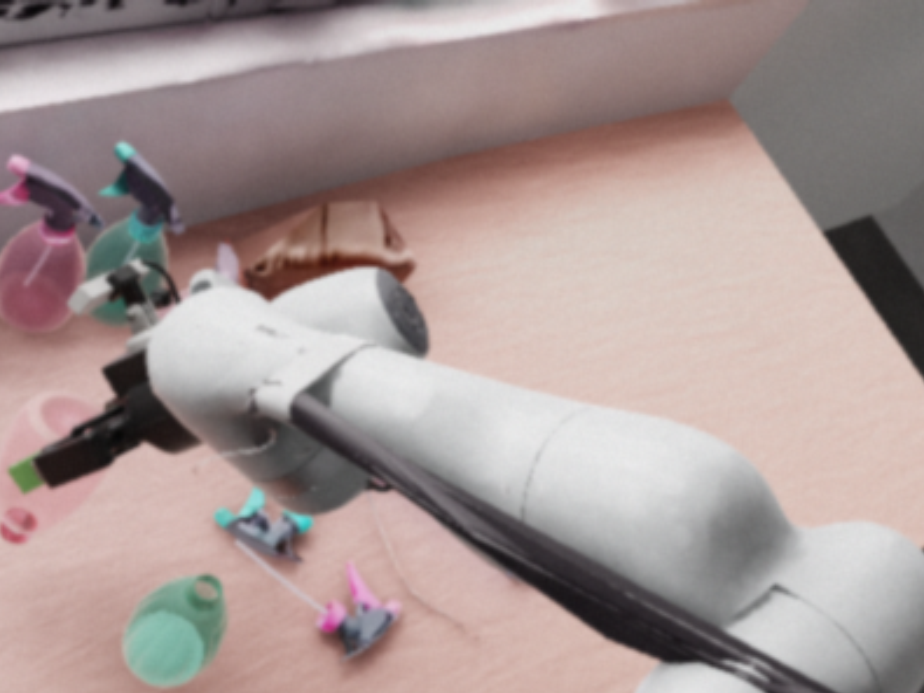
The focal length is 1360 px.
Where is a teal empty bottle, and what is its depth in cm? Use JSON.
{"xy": [192, 626], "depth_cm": 114.4}
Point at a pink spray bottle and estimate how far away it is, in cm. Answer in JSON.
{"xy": [38, 293], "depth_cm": 128.1}
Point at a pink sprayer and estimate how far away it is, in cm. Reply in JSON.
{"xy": [370, 626], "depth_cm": 133.3}
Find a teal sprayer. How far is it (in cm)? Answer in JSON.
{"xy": [256, 532], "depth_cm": 132.4}
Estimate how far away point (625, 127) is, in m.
1.971
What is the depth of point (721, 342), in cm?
183.6
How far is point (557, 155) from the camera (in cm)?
186.4
